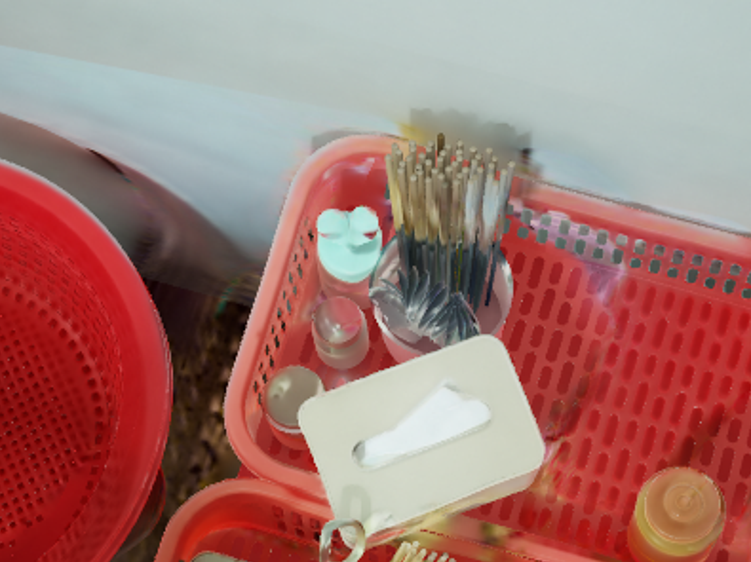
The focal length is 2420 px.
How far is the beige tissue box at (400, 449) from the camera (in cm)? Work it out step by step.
True size ≈ 17.1 cm
Endpoints: (321, 480), (528, 400)
Size in the image = √((528 − 321)² + (480 − 400)²) = 222 px
Depth = focal length × true size ÷ size in the image = 2420 × 17.1 ÷ 222 = 186.4 cm
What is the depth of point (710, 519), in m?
1.856
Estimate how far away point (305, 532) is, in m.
1.994
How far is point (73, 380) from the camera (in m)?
2.273
